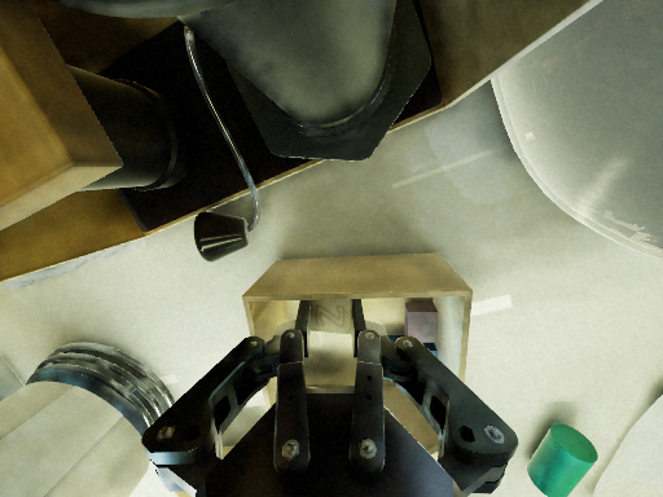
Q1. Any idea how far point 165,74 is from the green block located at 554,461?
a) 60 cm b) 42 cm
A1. b

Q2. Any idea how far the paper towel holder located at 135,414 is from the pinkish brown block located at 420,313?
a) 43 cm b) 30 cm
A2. b

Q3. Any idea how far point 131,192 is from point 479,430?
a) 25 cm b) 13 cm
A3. a

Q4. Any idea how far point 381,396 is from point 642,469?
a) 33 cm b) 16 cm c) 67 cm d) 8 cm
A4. a

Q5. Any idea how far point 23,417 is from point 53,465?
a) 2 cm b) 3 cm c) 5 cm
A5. c

